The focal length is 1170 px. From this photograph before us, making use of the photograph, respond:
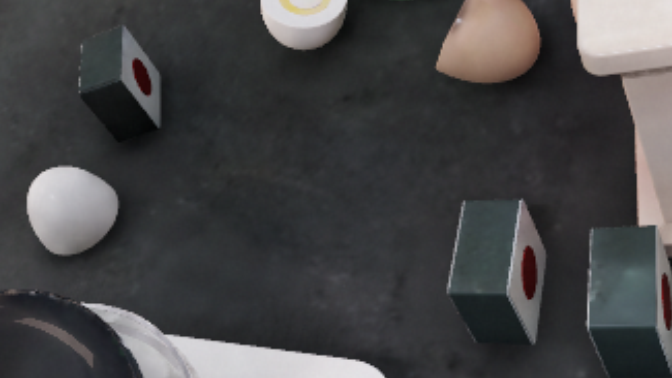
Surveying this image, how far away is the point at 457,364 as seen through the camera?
412 mm

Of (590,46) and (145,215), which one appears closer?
(590,46)

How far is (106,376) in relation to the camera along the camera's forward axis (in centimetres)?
28.8

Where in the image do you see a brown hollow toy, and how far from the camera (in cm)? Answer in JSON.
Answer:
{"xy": [491, 19], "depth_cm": 44.9}

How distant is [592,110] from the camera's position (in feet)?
1.49

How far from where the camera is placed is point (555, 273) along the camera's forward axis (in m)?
0.42

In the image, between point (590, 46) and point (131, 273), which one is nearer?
point (590, 46)

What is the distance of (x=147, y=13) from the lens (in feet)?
1.94

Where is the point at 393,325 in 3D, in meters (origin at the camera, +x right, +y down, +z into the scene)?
(0.021, 0.050, 0.431)

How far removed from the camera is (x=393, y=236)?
0.45m

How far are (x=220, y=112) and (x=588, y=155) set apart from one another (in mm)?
173

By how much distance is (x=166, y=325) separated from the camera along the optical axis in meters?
0.47

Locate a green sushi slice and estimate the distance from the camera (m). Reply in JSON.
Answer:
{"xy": [480, 288], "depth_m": 0.383}

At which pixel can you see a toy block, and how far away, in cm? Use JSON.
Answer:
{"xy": [125, 96], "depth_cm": 51.7}

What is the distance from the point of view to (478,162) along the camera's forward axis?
1.507 feet

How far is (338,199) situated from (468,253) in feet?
0.31

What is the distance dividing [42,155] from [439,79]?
7.71 inches

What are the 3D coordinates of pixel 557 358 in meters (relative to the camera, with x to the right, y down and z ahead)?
(0.075, 0.057, 0.400)

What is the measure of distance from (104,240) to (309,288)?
106 mm
